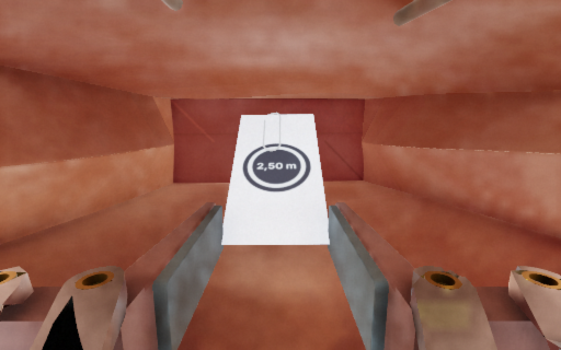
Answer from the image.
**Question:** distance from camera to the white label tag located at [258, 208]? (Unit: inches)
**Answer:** 5.1in, roughly.

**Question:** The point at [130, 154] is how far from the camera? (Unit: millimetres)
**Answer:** 180mm.

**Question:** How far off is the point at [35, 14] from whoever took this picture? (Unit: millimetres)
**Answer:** Somewhere near 77mm.

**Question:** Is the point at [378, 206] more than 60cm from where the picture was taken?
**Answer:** No.

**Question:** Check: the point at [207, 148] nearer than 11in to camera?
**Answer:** No.

